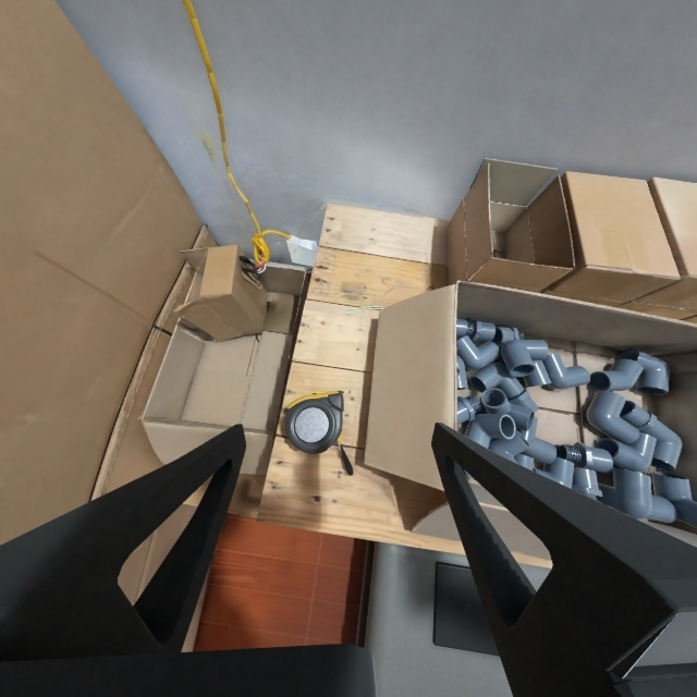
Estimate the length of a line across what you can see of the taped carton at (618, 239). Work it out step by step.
True size: about 16.1 cm
Edge pixels: (612, 300), (625, 177)
Size in pixels = sqrt((625 - 612)^2 + (300 - 177)^2) = 124 px
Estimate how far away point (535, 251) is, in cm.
32.8
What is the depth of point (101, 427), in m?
0.332
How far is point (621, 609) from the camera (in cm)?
4.1
